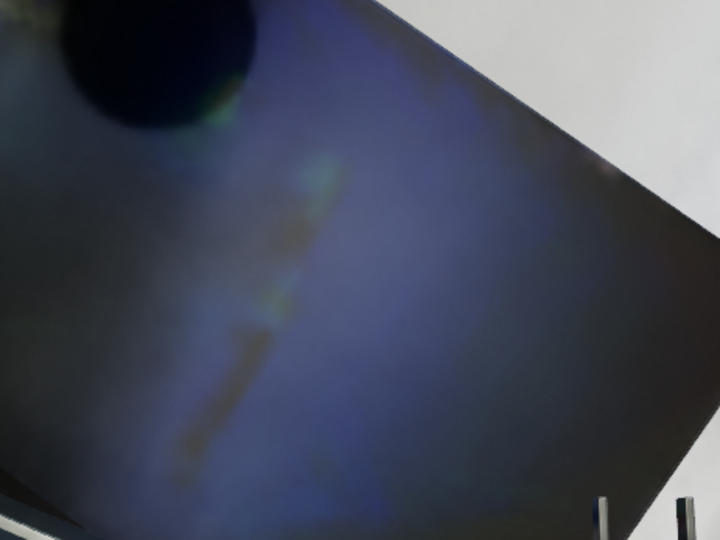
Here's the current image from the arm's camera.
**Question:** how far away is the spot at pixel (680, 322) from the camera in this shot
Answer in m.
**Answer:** 0.271 m.

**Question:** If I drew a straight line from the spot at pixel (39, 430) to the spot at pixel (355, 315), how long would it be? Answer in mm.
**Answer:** 87 mm.

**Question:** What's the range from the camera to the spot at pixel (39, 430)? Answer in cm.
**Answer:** 27.9 cm.

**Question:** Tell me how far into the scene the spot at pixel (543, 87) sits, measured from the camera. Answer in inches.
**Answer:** 39.2 in.

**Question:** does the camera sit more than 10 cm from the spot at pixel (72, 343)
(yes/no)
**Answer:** Yes.

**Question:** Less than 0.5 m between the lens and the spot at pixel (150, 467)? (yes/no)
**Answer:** Yes.

